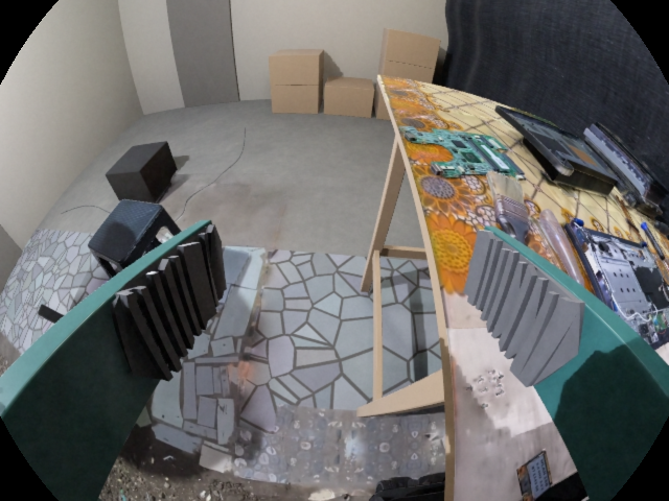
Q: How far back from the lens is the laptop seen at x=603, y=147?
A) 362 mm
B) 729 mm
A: A
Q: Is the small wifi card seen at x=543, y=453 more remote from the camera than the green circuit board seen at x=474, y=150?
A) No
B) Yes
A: A
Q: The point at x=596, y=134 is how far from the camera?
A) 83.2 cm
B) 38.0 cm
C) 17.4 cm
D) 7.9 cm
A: B
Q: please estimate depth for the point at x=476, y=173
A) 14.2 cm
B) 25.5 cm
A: B
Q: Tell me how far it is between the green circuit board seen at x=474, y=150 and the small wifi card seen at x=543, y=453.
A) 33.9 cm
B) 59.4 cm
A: A
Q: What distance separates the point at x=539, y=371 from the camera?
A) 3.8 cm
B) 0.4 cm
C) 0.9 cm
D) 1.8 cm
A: A
